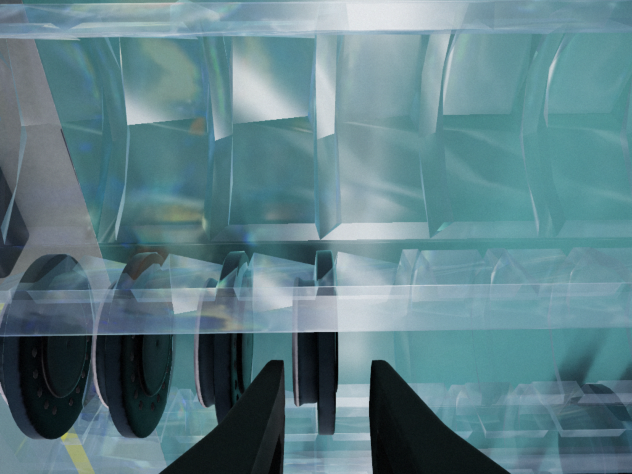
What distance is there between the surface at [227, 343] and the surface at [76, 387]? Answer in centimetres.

4.9 centimetres.

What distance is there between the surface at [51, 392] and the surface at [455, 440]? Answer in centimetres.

8.5 centimetres.

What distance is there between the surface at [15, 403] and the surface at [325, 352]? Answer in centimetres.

6.0 centimetres.

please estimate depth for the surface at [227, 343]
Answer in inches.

4.4 inches.

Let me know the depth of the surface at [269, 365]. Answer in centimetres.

11.5 centimetres.

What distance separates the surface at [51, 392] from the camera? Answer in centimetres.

12.3 centimetres.

